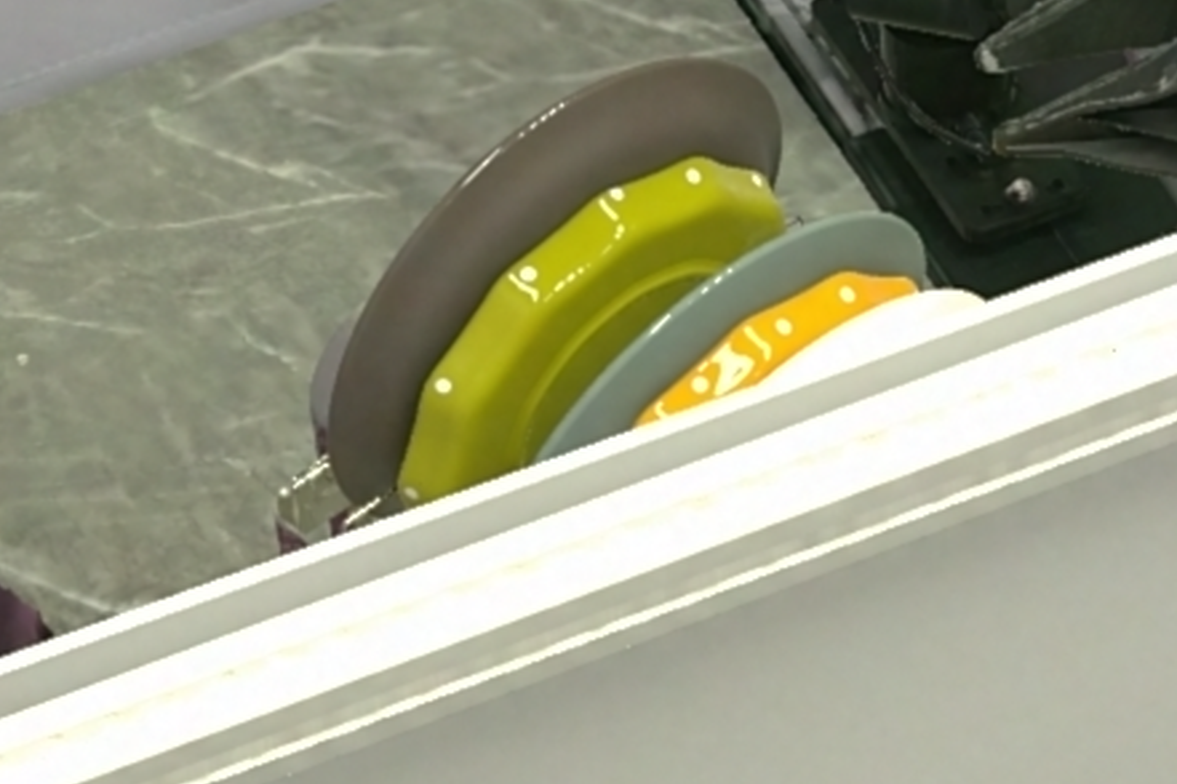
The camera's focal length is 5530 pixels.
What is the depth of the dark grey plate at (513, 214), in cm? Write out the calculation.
Physical size ~ 21.5 cm
Opposite edges: (328, 407), (755, 74)
Size in pixels = sqrt((755 - 328)**2 + (407 - 74)**2) = 541 px
Depth = focal length * physical size / size in pixels = 5530 * 21.5 / 541 = 219.8 cm
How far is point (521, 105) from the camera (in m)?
2.89
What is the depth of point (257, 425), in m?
2.74
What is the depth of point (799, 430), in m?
1.50
